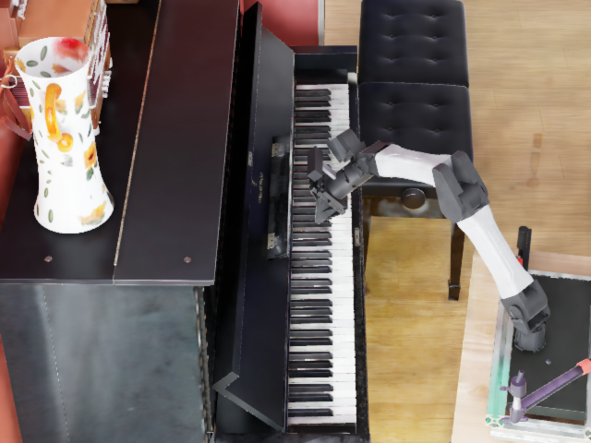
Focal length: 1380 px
- Which of these is closer to the viewer: the piano top lid at <191, 131> or the white floral container at <64, 125>?
- the white floral container
- How far back from the lens is the black piano panel at <263, 222>? [metres]
- 3.18 m
- From this vantage point, how far off is the surface at <317, 371>? [metres]
- 2.97 m
- Please compare the surface at <321, 275> and the surface at <383, 199> and say which is nearer to the camera.
- the surface at <321, 275>
